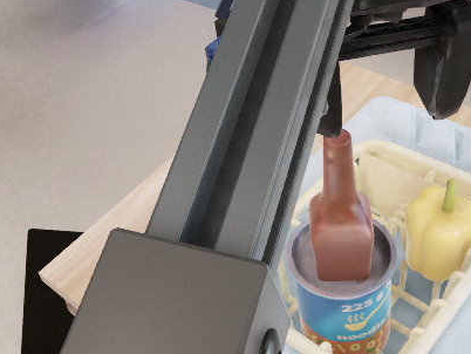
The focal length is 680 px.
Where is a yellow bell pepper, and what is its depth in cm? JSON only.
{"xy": [432, 231], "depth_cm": 44.1}
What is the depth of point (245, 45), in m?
0.135
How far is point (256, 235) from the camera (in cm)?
11.3
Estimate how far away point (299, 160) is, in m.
0.133
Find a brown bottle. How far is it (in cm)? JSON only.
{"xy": [333, 213], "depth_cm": 37.5}
